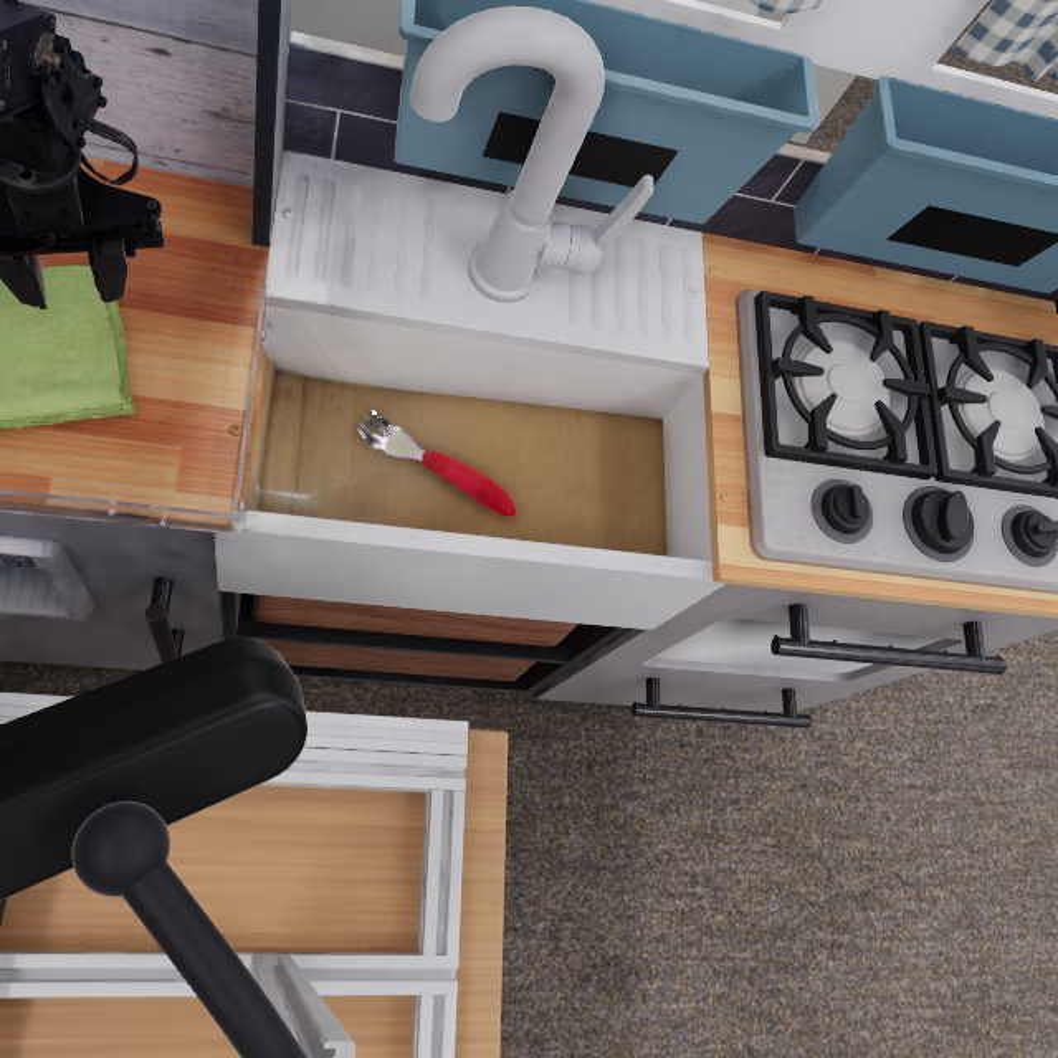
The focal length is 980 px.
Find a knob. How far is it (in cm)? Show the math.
Position in the image: (931, 513)
Opposite edges: (930, 491), (955, 552)
Size in pixels = √((955 − 930)² + (552 − 491)²) = 66 px
Actual size ≈ 4.7 cm
Depth = focal length × actual size / size in pixels = 980 × 4.7 / 66 = 69.8 cm
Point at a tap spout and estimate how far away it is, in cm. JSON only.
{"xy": [467, 37], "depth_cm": 49.0}
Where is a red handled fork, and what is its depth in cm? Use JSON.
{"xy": [473, 485], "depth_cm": 74.3}
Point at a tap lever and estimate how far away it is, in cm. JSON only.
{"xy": [586, 248], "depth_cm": 66.4}
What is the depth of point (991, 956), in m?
1.21
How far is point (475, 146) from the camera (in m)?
0.63
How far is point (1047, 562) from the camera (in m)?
0.73
